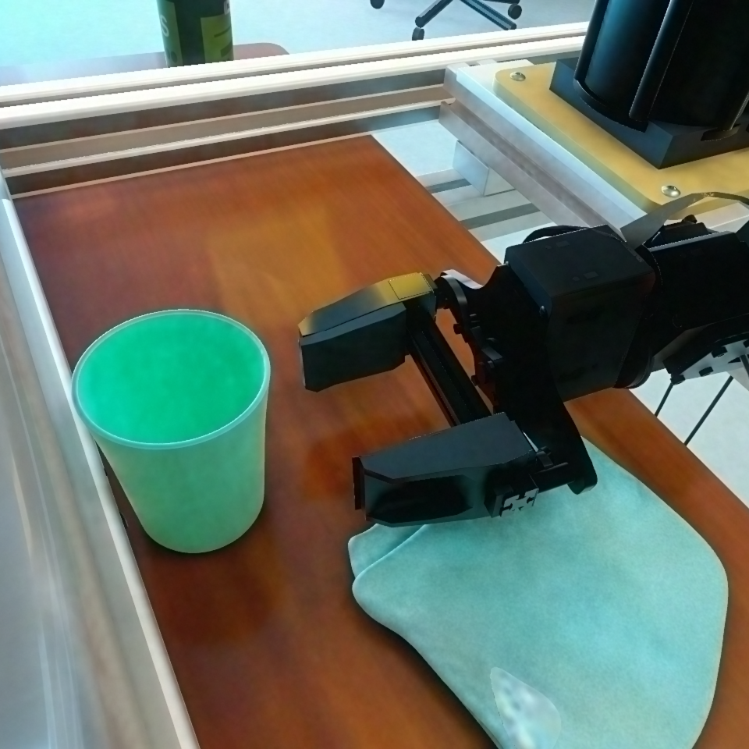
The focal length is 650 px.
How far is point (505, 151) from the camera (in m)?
0.381
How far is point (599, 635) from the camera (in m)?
0.193
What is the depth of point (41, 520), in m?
0.117
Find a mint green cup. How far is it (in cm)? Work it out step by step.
Location: (157, 407)
Edge pixels: (135, 318), (253, 522)
Size in pixels = √((253 − 135)² + (522 − 318)²) = 236 px
Actual size ≈ 7.2 cm
Distance = focal length × actual size ÷ size in pixels = 650 × 7.2 ÷ 236 = 19.8 cm
